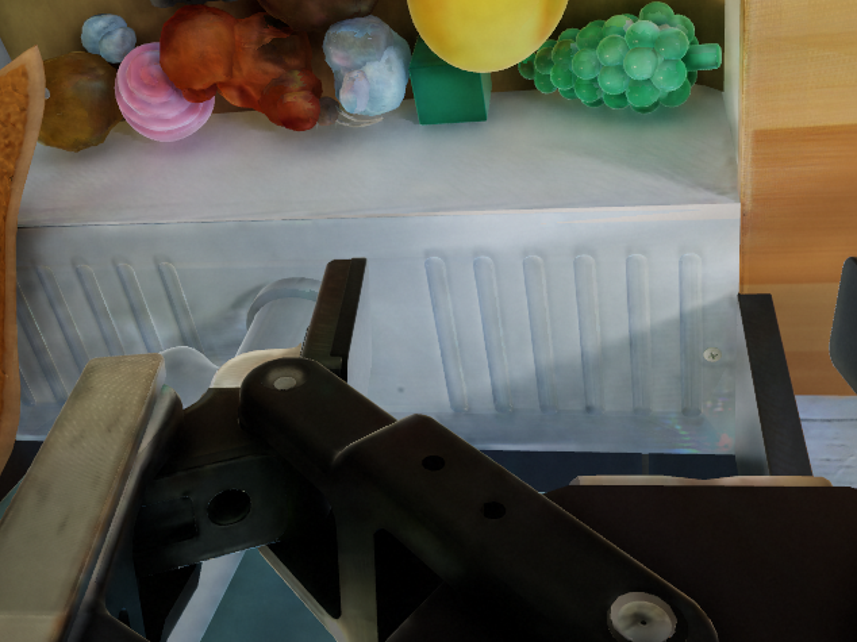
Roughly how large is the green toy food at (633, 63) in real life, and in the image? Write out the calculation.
Actual size ≈ 6.8 cm
Opposite edges: (542, 93), (698, 43)
Size in pixels = √((698 - 542)² + (93 - 43)²) = 164 px
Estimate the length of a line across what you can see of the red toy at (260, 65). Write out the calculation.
Actual size ≈ 6.8 cm
Opposite edges: (159, 38), (321, 82)
Size in pixels = √((321 - 159)² + (82 - 38)²) = 168 px
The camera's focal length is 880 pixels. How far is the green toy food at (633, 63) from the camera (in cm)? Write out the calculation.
Depth = focal length × actual size / size in pixels = 880 × 6.8 / 164 = 36.5 cm
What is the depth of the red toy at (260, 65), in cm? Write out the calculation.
Depth = focal length × actual size / size in pixels = 880 × 6.8 / 168 = 35.6 cm
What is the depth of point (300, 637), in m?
0.265
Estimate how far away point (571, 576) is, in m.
0.077
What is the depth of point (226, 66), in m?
0.363
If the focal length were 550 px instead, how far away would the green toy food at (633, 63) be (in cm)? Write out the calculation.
Depth = focal length × actual size / size in pixels = 550 × 6.8 / 164 = 22.8 cm
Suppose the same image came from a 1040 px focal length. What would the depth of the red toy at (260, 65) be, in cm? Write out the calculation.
Depth = focal length × actual size / size in pixels = 1040 × 6.8 / 168 = 42.1 cm
